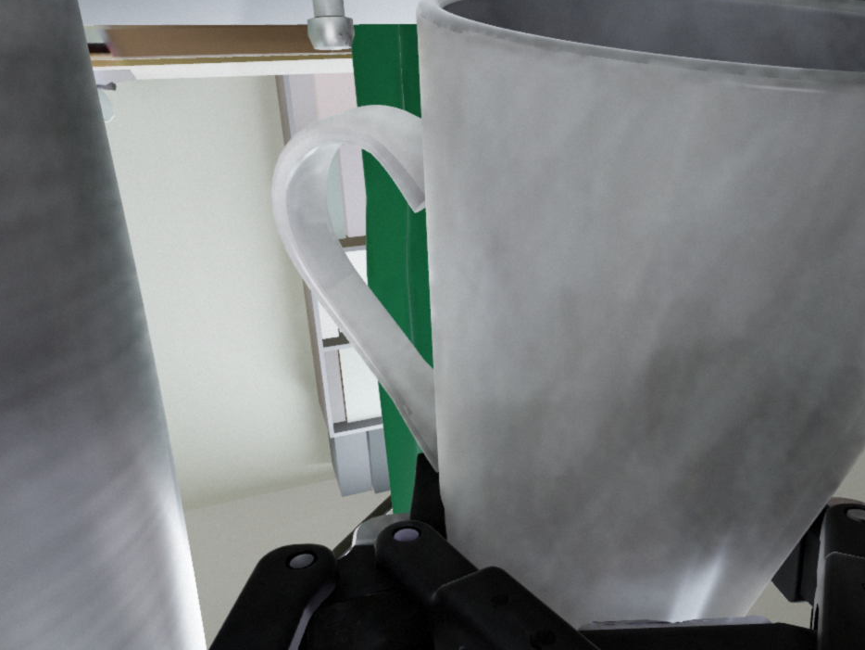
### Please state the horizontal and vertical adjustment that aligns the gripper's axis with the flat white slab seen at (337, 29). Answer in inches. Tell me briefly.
Slide 2.4 in to the left and 4.4 in up.

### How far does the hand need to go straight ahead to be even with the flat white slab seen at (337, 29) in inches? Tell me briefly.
0.4 in in the pointing direction.

